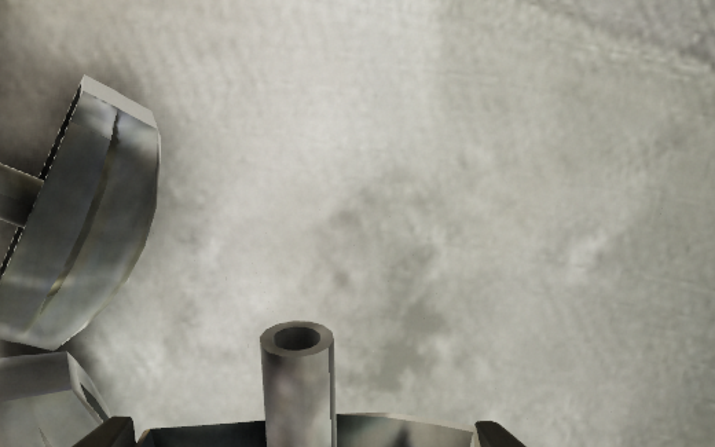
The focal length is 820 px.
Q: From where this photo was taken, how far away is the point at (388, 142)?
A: 16.7 cm, roughly.
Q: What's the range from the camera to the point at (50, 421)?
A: It's 13.6 cm away.
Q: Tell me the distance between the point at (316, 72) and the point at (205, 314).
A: Best guess: 5.4 cm.
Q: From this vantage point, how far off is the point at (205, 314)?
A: About 16.6 cm from the camera.
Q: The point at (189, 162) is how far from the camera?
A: It's about 16.3 cm away.
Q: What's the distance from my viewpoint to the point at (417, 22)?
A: 16.5 cm from the camera.
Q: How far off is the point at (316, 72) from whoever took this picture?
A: 16.4 cm, roughly.
